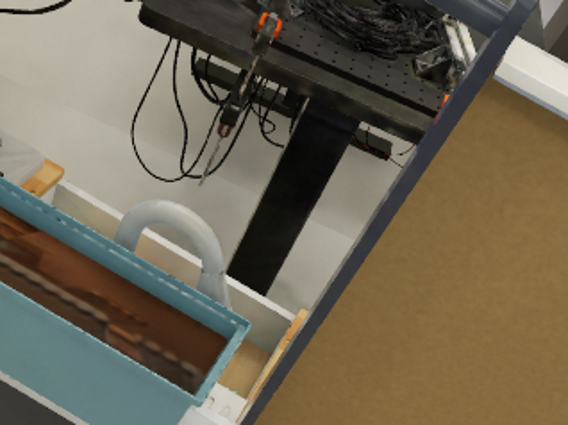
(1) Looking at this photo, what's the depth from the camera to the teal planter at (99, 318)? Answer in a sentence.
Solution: I'd say 24.7 in.
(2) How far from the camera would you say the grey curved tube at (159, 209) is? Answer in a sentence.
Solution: It's roughly 25.5 in from the lens.
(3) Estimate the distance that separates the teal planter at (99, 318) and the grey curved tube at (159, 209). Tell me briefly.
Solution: Around 3.9 in.
